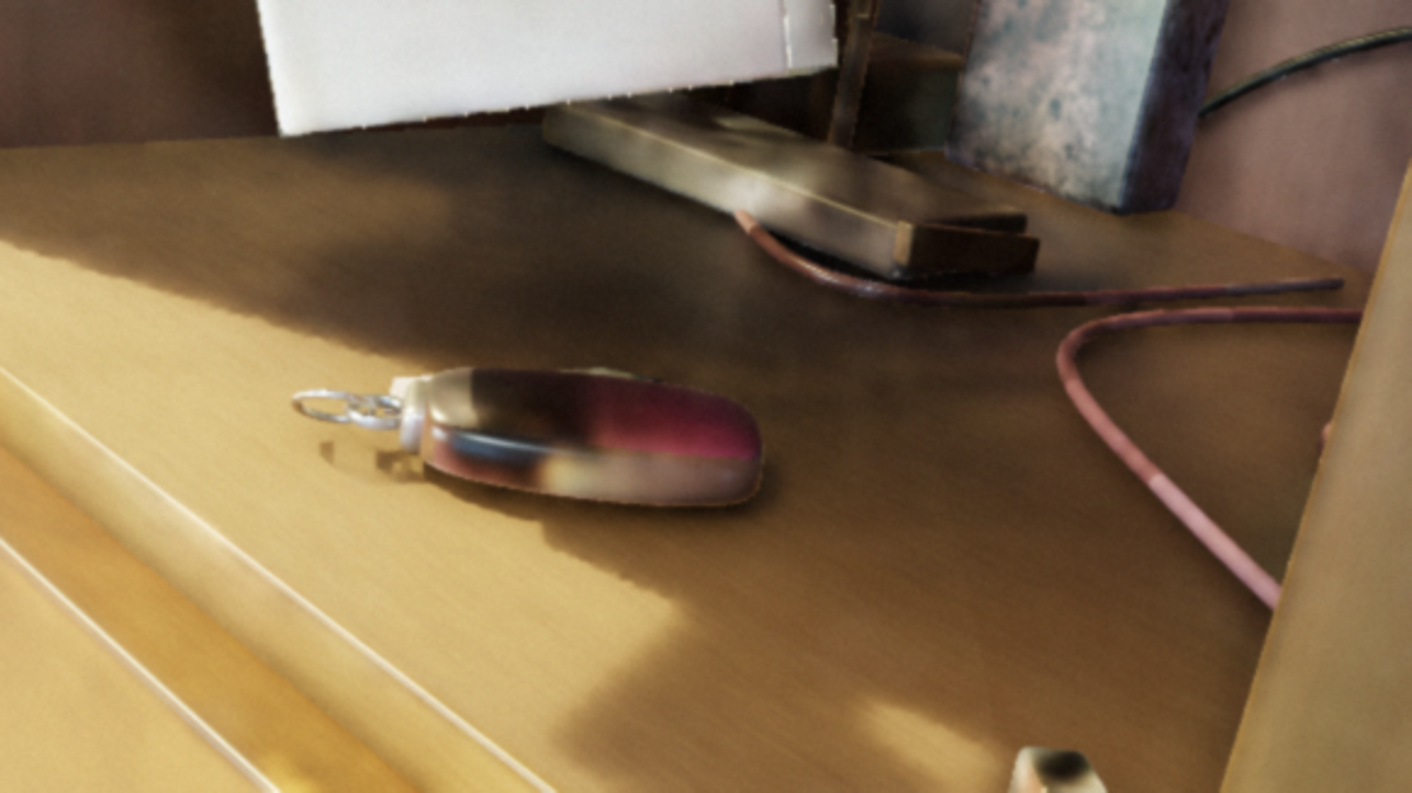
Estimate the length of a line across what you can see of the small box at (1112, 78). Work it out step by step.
Actual size ≈ 7.2 cm
Edges: (966, 46), (1204, 98)
Size in pixels = sqrt((1204 - 966)^2 + (98 - 46)^2) = 244 px
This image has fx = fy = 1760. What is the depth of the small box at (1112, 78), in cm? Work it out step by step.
Distance from the camera = focal length * actual size / size in pixels = 1760 * 7.2 / 244 = 51.9 cm
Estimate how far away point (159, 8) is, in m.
0.42
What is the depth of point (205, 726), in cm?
21.8
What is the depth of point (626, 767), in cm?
20.2
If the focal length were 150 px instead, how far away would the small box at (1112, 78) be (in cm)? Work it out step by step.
Distance from the camera = focal length * actual size / size in pixels = 150 * 7.2 / 244 = 4.4 cm
